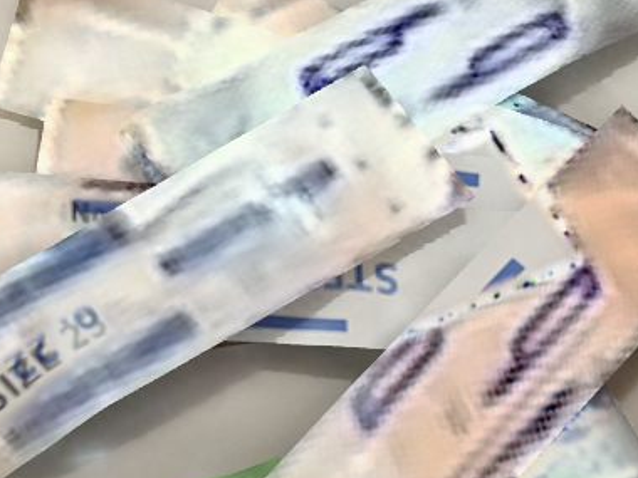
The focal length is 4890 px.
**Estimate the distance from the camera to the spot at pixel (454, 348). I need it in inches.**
27.0

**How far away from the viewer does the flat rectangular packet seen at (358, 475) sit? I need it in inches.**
26.6

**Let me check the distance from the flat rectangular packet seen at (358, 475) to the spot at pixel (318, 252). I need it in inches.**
1.3

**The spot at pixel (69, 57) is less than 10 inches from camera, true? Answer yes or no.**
no

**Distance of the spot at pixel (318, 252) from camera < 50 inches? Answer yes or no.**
yes

